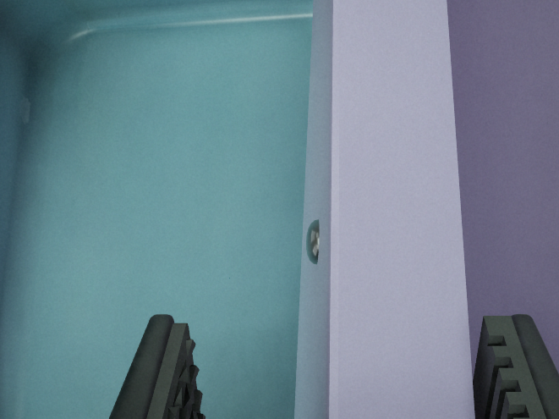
alignment move for the point at [380, 153]? Reply in plain English.
In its own frame, the gripper should go toward the point at [380, 153] by 0.6 cm to the right and 2.9 cm up.

Tell me the along-axis distance from the gripper's tips to the point at [380, 153]. Reply in plain English.
The fingertips would draw level with the point at [380, 153] after a forward move of 1.7 cm.

Teleop question: on the wrist feed, do I drive up or down to aim at the point at [271, 416]? Reply in plain English.
To point straight at the point at [271, 416], the robot's hand shifts in its camera picture down.

what's the side-to-side gap from the fingers to the point at [271, 416]
Reply in plain English.
Measured sideways from the fingers, the position of the point at [271, 416] is 2.9 cm to the left.

Give me the range from the camera to the point at [271, 416]. Reply in plain English.
In this image, the depth of the point at [271, 416] is roughly 32.7 cm.

